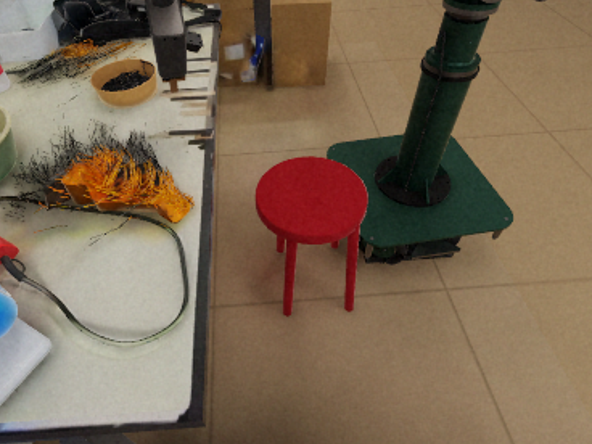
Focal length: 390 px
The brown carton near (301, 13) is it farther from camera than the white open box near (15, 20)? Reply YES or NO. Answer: YES
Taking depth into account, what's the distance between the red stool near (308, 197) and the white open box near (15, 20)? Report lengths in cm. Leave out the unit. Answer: 97.1
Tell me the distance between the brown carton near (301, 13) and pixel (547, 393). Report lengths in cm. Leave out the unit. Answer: 183.4
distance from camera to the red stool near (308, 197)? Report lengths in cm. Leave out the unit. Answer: 106.5
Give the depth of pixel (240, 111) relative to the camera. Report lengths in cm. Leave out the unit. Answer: 207.3
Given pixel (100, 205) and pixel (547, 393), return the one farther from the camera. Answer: pixel (547, 393)
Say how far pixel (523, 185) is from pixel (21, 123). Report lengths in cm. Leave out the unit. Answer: 182.4
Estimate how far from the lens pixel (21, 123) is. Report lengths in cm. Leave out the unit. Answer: 77.5
